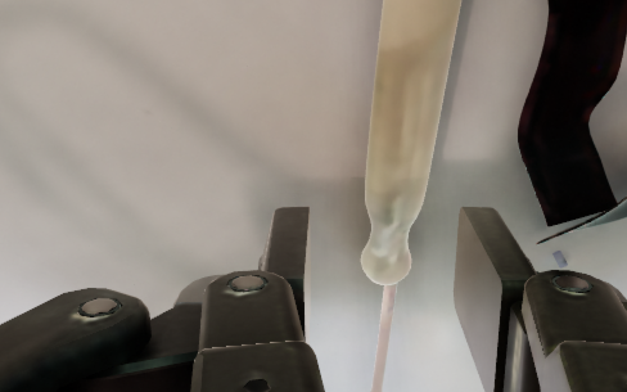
camera depth of the black strip near 572,166 = 5.1 inches.
Euclidean distance the screwdriver near 407,27 to the black strip near 572,166 = 1.9 inches.
the spot at 531,130 distance from viewpoint = 5.0 inches.
foreground pick, the spot at 550,61 vs the spot at 512,311 = The spot at 512,311.
depth reading for the screwdriver near 407,27 = 4.1 inches.
